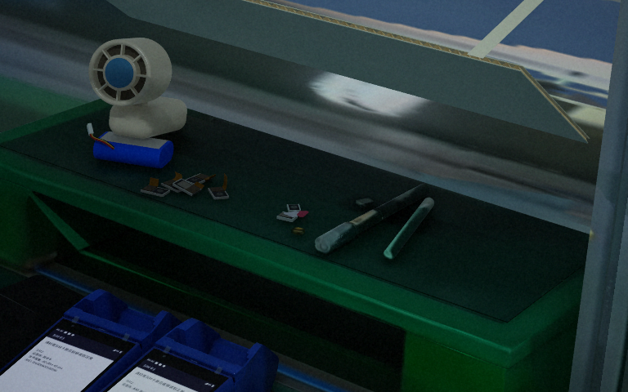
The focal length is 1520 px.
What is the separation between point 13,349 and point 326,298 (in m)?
0.283

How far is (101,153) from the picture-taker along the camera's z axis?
1424mm

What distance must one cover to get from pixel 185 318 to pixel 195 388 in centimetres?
21.2

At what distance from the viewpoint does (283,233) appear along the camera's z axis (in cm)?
129.8

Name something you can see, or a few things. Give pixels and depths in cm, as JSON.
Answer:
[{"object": "blue block", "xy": [121, 146], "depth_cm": 141.9}, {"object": "handheld fan", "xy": [114, 73], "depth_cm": 137.8}, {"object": "green stick", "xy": [430, 203], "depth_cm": 135.3}]

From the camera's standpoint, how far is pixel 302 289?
48.67 inches

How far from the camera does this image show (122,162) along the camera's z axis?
1.431 meters

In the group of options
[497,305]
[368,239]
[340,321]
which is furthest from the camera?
[340,321]

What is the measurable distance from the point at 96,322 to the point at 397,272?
0.248 m

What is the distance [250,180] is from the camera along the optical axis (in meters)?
1.408

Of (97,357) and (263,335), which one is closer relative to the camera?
(97,357)

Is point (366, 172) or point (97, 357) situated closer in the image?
point (97, 357)

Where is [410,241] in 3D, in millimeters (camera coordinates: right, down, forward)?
(82, 39, 1297)

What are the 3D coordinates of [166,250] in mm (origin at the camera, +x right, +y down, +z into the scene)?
(-146, 54, 1508)

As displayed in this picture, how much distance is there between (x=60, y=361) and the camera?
1200mm

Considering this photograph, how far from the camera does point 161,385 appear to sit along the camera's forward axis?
1169 millimetres

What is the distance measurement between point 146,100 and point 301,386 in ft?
1.050

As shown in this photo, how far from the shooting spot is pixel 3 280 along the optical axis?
1427 millimetres
